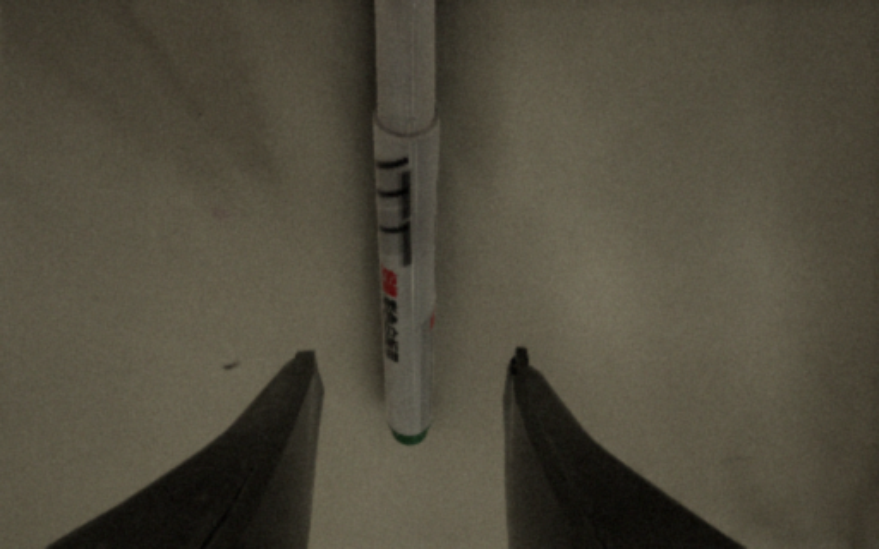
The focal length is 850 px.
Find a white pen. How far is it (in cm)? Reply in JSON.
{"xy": [412, 67], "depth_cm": 11.5}
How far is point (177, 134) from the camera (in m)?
0.136
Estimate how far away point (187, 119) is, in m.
0.133
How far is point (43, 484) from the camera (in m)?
0.241
